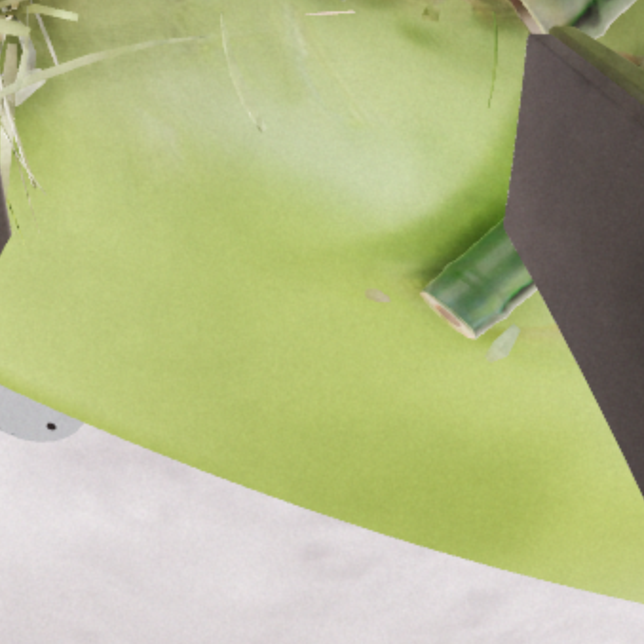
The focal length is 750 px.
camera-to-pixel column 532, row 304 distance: 257 millimetres
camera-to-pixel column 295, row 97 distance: 208 millimetres
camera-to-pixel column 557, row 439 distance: 299 millimetres
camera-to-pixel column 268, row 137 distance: 214 millimetres
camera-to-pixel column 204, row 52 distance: 198 millimetres
